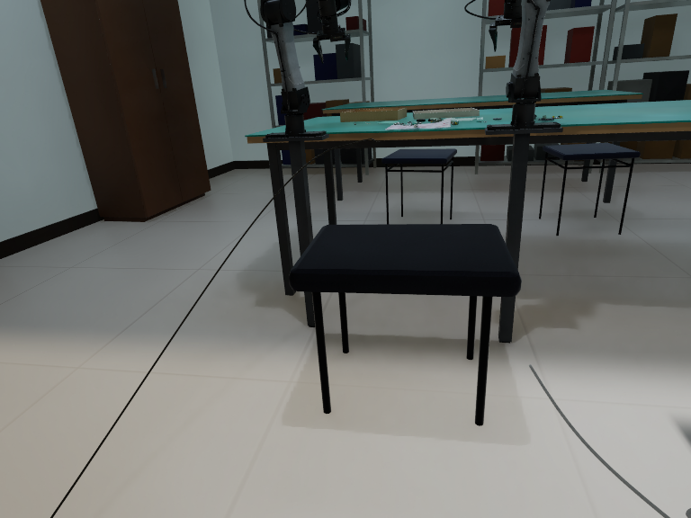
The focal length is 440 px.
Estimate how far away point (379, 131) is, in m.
1.545
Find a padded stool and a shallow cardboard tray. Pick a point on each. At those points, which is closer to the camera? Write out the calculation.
Padded stool: pixel (381, 259), depth ~ 112.3 cm
Shallow cardboard tray: pixel (462, 112), depth ~ 188.5 cm
Compare the depths: 112.3 < 188.5
Closer: padded stool
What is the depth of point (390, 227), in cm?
136.2
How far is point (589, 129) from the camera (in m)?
1.380
